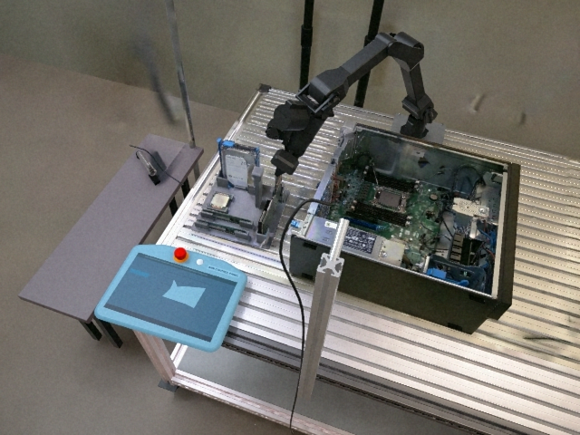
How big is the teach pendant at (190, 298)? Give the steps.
Physical span ≈ 29.9 cm
Endpoints: (115, 275), (234, 312)
Span in the image = √((234 − 115)² + (312 − 275)²) = 125 px
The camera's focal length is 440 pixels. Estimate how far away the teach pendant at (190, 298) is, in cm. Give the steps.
Depth = focal length × physical span ÷ span in the image = 440 × 29.9 ÷ 125 = 105.2 cm
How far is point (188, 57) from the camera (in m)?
2.313
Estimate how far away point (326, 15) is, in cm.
190.0
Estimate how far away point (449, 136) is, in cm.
143.1
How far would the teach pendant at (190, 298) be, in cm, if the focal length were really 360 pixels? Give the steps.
Depth = focal length × physical span ÷ span in the image = 360 × 29.9 ÷ 125 = 86.1 cm
